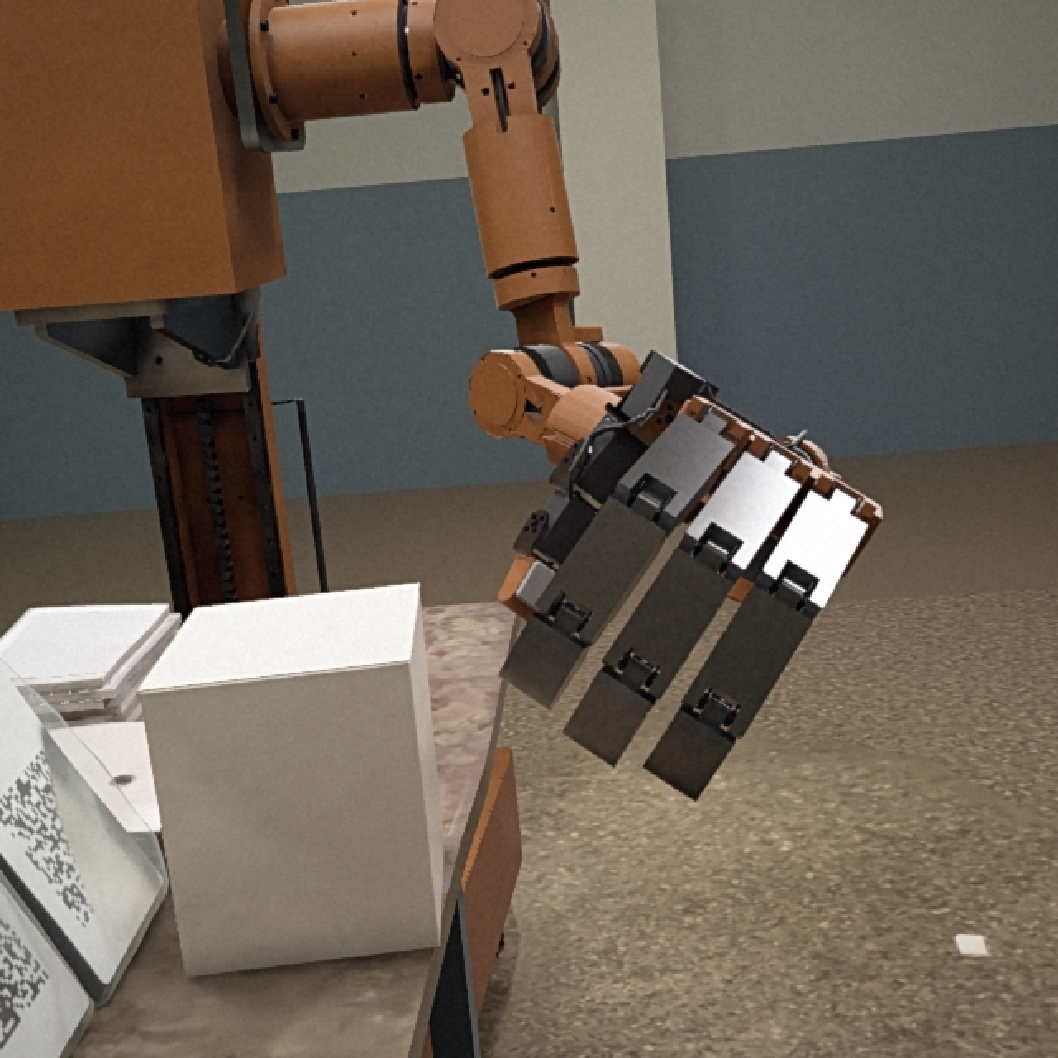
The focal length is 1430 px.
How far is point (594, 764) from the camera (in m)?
2.491
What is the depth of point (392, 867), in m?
0.658
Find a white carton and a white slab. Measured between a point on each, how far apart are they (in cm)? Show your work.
White carton: pixel (285, 708), depth ≈ 63.2 cm
White slab: pixel (111, 635), depth ≈ 97.9 cm
Difference across the image ≈ 17.9 cm
Depth difference = 97.9 - 63.2 = 34.7 cm
Distance = √(difference across the image² + depth difference²) = √(17.9² + 34.7²) = 39.0 cm
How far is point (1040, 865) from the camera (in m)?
2.051
